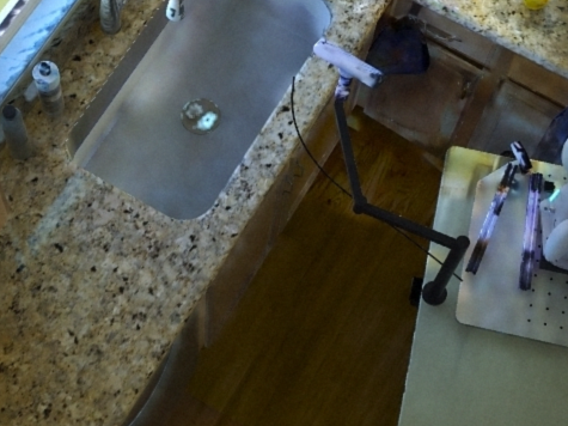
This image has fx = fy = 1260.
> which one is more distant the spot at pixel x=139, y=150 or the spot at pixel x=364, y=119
spot at pixel x=364, y=119
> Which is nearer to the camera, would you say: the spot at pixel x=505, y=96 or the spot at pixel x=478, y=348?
spot at pixel x=478, y=348
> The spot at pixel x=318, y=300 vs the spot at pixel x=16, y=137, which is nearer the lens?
spot at pixel x=16, y=137
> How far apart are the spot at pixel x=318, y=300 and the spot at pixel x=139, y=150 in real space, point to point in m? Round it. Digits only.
0.9
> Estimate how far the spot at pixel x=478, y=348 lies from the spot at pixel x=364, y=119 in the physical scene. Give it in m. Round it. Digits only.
1.4
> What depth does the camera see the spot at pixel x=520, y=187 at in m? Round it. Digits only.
3.2
